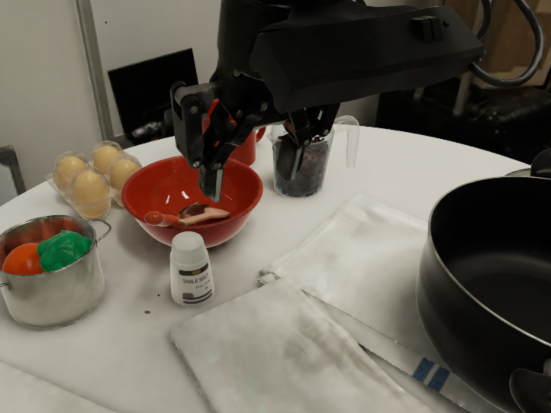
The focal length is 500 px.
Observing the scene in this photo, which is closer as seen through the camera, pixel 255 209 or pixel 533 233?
pixel 533 233

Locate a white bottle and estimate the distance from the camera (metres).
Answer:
(201, 288), 0.493 metres

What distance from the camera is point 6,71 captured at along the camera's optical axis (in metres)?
0.978

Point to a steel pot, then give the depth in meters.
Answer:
(82, 283), 0.470 meters

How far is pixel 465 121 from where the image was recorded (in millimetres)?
1253

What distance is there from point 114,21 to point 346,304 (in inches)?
32.28

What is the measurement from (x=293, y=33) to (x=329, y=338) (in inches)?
11.31

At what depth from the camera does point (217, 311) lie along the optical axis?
489 mm

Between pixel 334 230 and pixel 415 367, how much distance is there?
0.673 ft

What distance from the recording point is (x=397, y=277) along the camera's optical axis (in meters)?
0.541

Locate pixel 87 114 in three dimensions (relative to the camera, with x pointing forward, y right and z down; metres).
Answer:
(1.108, -0.411, -0.200)

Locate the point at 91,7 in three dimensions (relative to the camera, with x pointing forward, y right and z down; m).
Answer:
(1.000, -0.361, -0.392)

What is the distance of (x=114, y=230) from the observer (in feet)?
1.984

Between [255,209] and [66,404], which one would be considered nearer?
[66,404]

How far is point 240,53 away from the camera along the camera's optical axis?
309 millimetres

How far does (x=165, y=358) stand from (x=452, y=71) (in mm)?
332

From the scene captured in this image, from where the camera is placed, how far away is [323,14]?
27.3 centimetres

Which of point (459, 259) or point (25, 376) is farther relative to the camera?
point (459, 259)

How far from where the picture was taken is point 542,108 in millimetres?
1238
